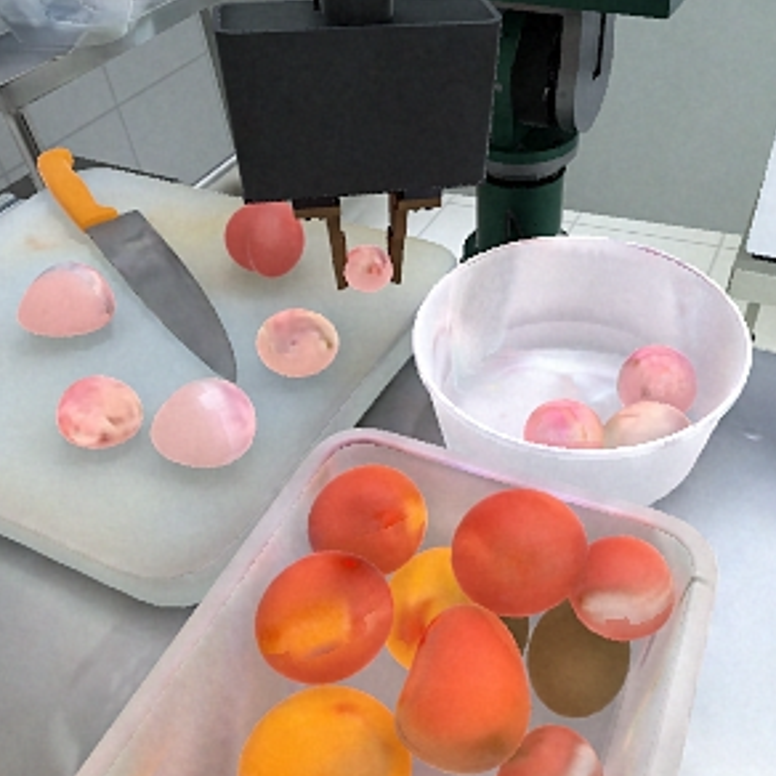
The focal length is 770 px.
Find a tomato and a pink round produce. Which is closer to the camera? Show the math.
Tomato: pixel (628, 585), depth ~ 30.5 cm
Pink round produce: pixel (62, 285), depth ~ 50.4 cm
Depths: 30.5 < 50.4
Closer: tomato
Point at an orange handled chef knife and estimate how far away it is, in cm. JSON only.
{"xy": [142, 243], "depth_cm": 60.4}
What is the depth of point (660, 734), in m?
0.270
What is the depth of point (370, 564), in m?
0.334
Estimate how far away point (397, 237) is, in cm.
47.1
